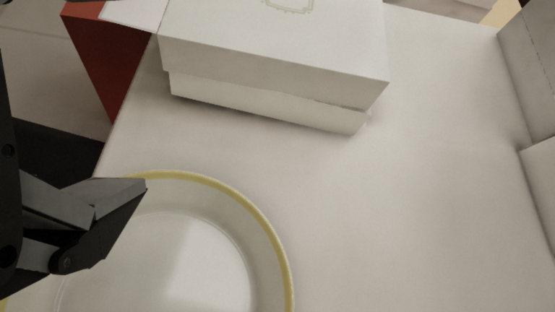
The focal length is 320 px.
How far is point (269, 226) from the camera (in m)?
0.248
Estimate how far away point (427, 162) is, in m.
0.352
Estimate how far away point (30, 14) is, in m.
1.244
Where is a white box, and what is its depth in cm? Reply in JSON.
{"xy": [298, 107], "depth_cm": 31.4}
